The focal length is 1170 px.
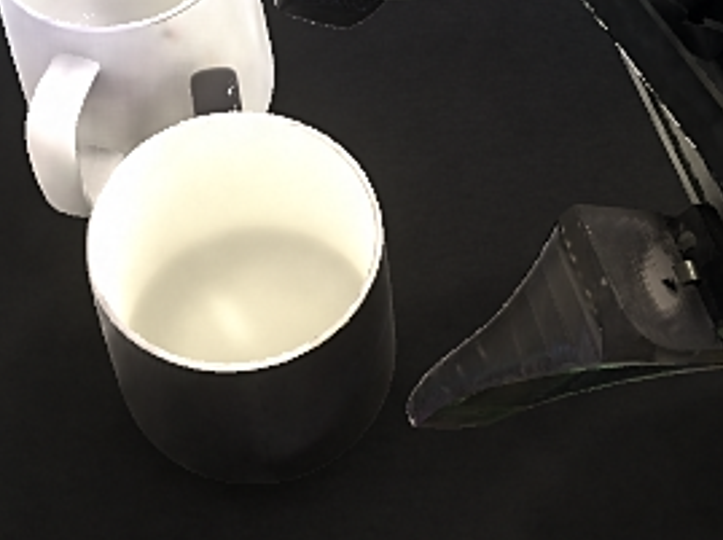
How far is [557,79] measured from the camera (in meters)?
0.46

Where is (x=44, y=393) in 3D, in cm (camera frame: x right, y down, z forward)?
(-10.9, 4.2, 39.8)

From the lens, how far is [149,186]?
0.35 meters

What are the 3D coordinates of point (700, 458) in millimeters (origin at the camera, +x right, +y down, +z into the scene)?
(111, 62, 389)

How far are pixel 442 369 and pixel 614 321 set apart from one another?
0.179 ft

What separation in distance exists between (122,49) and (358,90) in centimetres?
11.7

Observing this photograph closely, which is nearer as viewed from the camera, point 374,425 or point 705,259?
point 705,259

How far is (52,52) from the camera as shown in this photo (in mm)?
370

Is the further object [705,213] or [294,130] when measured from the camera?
[294,130]

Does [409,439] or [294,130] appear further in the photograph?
[409,439]

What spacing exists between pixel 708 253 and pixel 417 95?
0.28 meters

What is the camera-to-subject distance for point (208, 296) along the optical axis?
40.8cm

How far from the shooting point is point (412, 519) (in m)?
0.38

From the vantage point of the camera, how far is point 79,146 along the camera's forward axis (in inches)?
16.22

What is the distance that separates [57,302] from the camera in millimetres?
413

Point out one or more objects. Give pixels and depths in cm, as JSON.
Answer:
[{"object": "cup", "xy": [286, 259], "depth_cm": 41.3}]

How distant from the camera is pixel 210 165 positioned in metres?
0.36

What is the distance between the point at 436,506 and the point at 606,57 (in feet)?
0.63
